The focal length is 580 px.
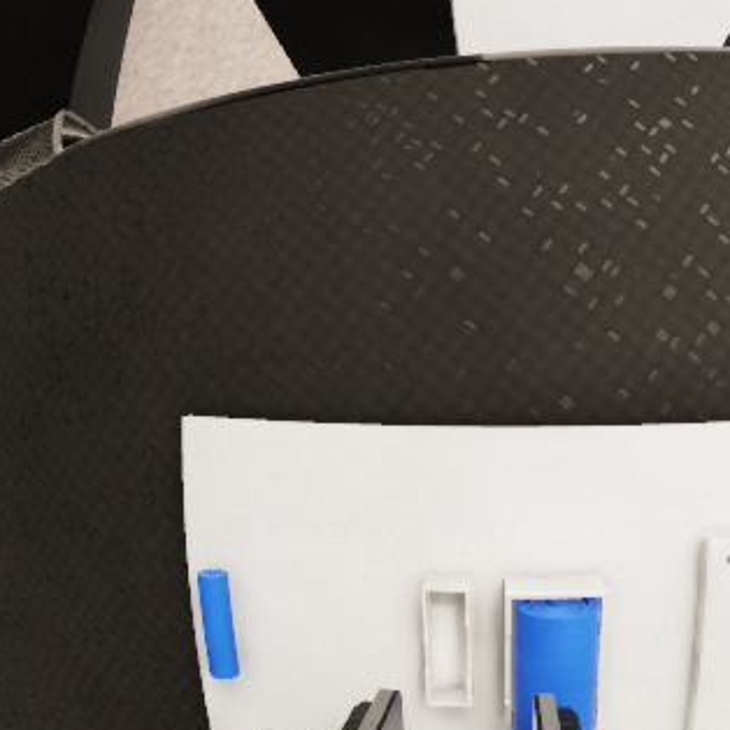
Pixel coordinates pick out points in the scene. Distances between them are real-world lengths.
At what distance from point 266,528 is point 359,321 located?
98 mm

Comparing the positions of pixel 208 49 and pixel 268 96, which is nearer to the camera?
pixel 268 96

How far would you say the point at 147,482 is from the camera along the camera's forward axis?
267 mm

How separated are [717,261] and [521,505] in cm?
13.4

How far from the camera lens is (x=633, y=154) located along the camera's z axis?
221 mm

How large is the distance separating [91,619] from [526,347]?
0.266 metres

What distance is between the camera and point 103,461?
0.274m

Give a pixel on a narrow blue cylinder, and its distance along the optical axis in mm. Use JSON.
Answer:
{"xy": [228, 661], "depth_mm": 234}

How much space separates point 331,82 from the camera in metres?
0.258

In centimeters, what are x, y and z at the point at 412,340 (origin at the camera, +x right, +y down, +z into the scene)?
(2.0, -1.0, 24.0)

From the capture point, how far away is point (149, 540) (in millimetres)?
266

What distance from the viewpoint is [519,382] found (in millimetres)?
229

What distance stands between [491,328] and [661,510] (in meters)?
0.103

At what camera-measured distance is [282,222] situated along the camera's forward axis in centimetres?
25.8

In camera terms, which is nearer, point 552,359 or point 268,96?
point 552,359

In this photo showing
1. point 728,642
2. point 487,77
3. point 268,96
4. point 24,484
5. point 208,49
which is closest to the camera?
point 728,642

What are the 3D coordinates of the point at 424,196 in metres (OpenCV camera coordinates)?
(0.024, -0.073, 0.243)

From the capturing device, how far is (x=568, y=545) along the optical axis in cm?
21.4
